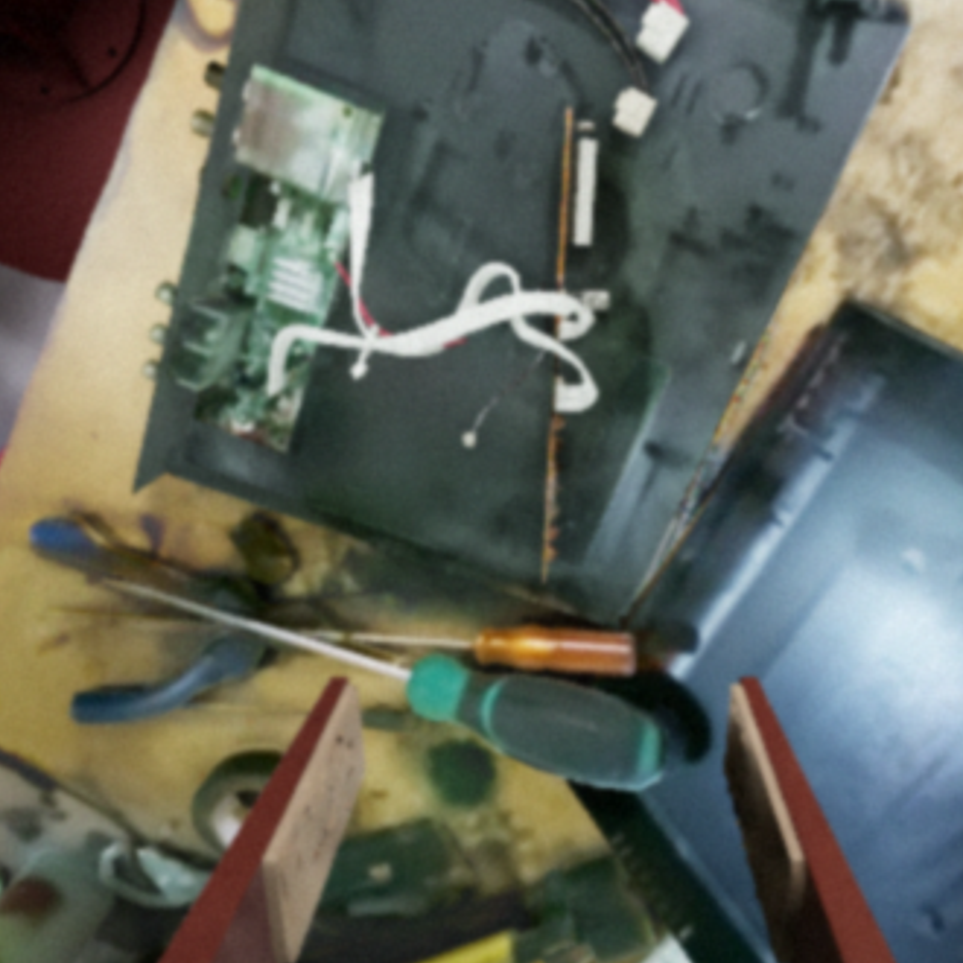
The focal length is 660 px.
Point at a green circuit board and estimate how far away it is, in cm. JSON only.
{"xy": [287, 124], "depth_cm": 23.3}
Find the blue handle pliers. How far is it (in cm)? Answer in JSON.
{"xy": [53, 526], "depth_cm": 30.1}
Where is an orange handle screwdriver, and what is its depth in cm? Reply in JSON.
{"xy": [605, 649], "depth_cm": 29.4}
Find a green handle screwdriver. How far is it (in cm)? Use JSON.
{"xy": [509, 716], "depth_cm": 28.8}
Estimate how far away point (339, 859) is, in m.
0.37
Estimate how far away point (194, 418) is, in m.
0.29
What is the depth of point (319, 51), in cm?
24.6
